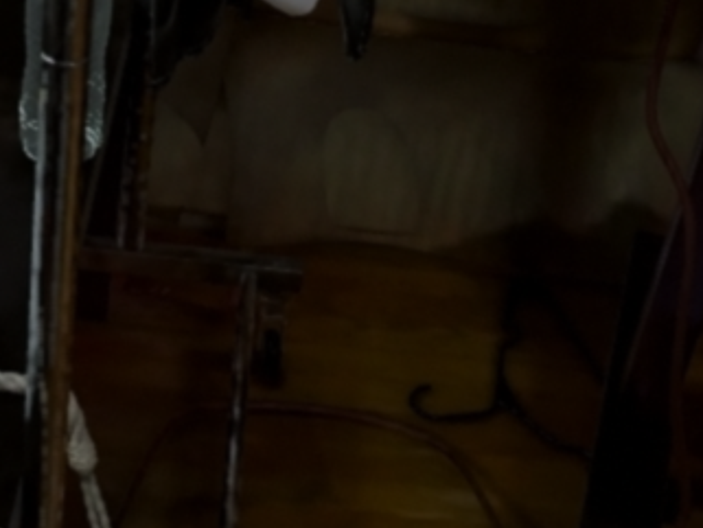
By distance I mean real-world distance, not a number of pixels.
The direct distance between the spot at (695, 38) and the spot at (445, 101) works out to 1 foot.
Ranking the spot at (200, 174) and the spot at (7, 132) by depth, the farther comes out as the spot at (200, 174).
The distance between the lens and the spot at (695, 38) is 6 feet.
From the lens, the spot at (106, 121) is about 5 feet away.
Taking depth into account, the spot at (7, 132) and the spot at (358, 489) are 2 feet apart.
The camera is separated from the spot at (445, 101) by 6 feet.
